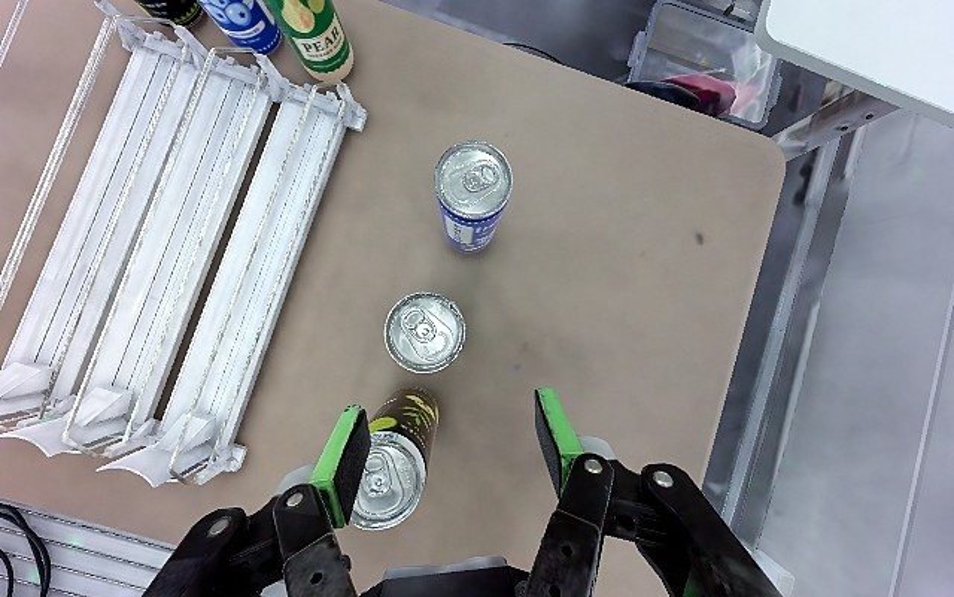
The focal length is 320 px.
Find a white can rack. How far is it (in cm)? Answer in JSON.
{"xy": [125, 223], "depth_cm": 31.0}
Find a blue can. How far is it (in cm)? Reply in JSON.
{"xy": [482, 202], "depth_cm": 21.0}
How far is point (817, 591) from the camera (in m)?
0.977
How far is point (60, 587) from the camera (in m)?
0.433
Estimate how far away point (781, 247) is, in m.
1.314
